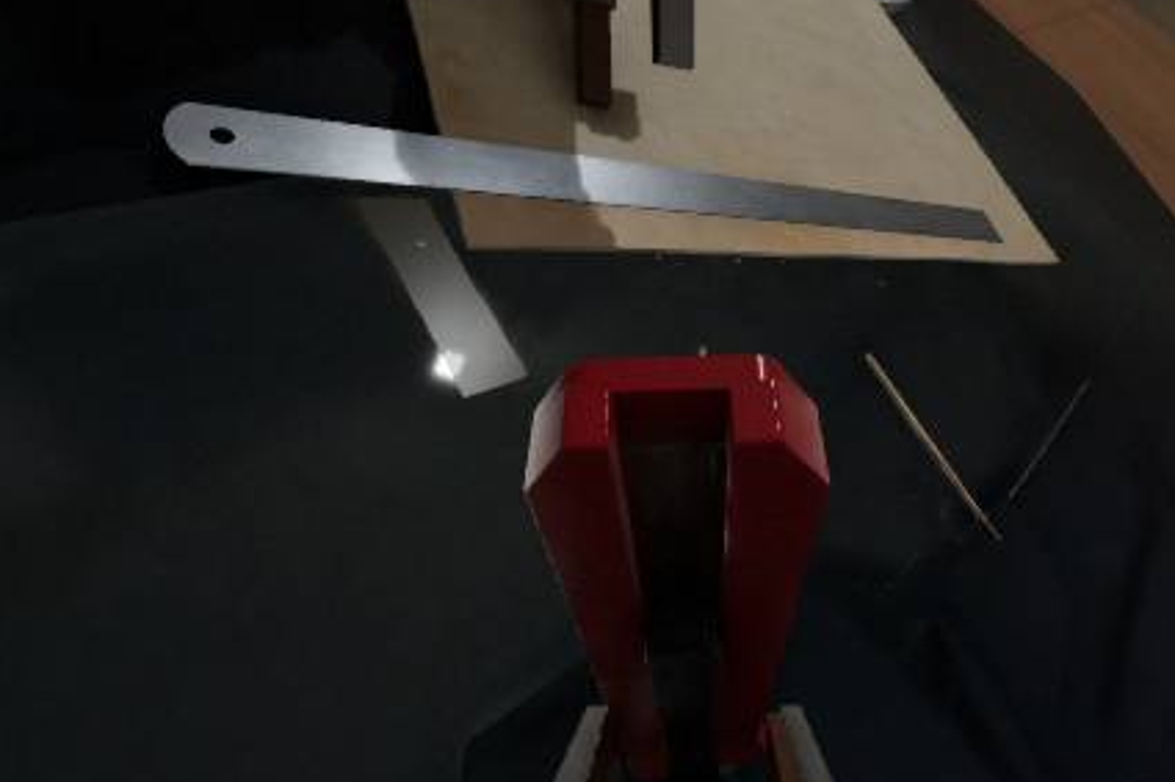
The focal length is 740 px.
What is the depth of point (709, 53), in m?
0.430
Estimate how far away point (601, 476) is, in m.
0.066
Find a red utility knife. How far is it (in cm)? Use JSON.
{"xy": [709, 587], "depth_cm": 9.8}
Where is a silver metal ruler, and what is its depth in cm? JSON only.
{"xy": [678, 186], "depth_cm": 34.5}
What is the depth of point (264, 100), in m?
0.274
